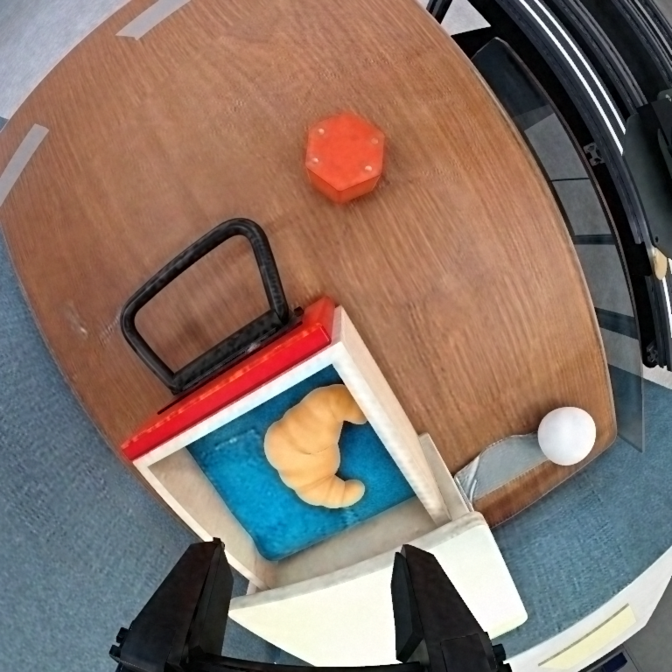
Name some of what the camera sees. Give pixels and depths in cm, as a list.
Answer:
- white egg (575, 427): 18.5 cm
- drawer (268, 373): 11.9 cm
- orange toy croissant (297, 442): 14.5 cm
- red hexagonal block (331, 158): 14.6 cm

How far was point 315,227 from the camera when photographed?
19.0cm

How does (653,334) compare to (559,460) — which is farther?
(653,334)

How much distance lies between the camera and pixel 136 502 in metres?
0.222

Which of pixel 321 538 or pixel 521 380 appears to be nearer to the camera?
pixel 321 538

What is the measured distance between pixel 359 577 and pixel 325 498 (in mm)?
44

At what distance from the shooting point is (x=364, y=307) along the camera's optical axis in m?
0.202

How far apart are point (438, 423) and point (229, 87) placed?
0.274 metres

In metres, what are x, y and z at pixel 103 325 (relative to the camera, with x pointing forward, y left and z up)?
(0.202, 0.173, 0.007)

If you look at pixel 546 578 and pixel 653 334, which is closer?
pixel 546 578

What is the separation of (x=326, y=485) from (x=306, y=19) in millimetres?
297

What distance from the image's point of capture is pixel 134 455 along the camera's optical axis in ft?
0.417

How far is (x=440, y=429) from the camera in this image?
0.221 meters

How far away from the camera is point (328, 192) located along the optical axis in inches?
6.72

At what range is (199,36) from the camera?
0.154 m

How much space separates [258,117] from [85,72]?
0.183m

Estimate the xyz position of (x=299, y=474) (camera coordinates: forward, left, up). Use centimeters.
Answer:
(14.8, 1.7, -6.7)

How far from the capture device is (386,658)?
0.150 m
